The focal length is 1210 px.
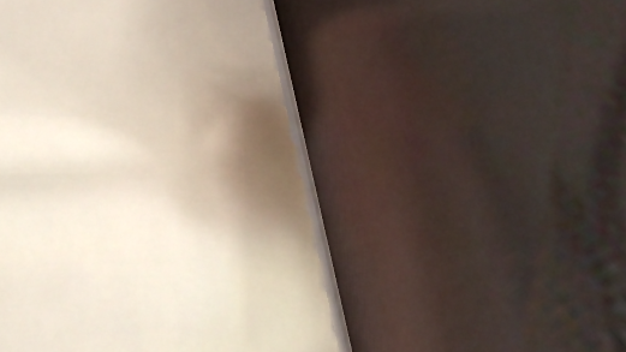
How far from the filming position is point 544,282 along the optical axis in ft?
0.515

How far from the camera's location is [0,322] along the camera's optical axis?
0.129m

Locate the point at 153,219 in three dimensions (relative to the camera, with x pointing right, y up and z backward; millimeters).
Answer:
(-18, -5, -136)

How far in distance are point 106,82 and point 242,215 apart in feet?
0.079

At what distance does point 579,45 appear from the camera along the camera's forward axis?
178 millimetres

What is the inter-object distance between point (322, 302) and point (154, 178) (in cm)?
2.4

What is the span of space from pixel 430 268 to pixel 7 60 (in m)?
0.060

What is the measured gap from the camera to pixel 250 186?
14.2 cm

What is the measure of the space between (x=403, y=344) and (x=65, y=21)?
58mm

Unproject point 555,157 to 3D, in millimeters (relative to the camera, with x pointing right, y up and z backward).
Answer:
(34, 2, -167)

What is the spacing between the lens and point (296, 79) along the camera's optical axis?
0.578 feet

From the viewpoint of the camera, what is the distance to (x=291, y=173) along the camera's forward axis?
0.481ft

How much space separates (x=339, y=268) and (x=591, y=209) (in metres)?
0.035

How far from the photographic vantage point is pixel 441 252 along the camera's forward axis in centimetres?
16.0

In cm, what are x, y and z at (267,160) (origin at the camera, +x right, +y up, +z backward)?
(-0.5, 0.2, -14.5)

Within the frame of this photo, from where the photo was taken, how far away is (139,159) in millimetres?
141

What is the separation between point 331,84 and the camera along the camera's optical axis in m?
0.176
